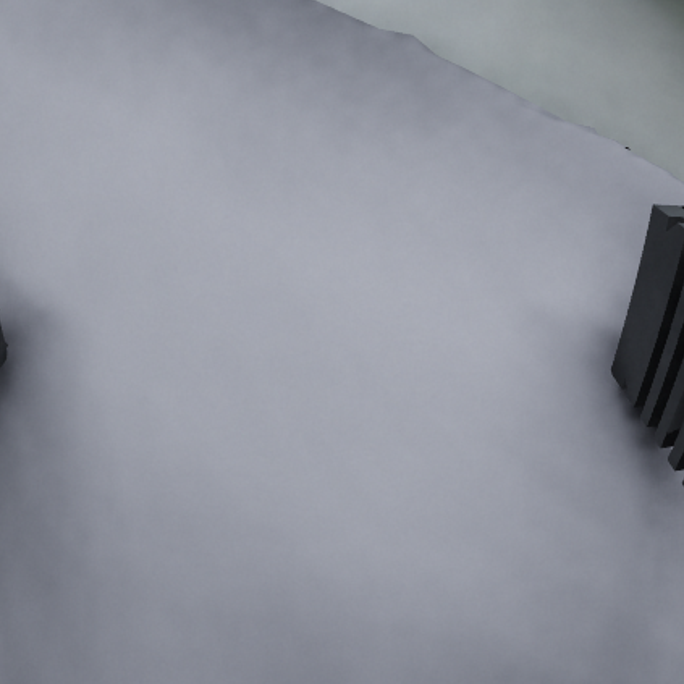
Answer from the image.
Looking through the camera, the spot at pixel <138, 198> is about 8.5 cm away.
The spot at pixel <367, 476> has a depth from the camera of 7.2 cm.
The distance from the camera to the spot at pixel <256, 455> is 7.2 cm.
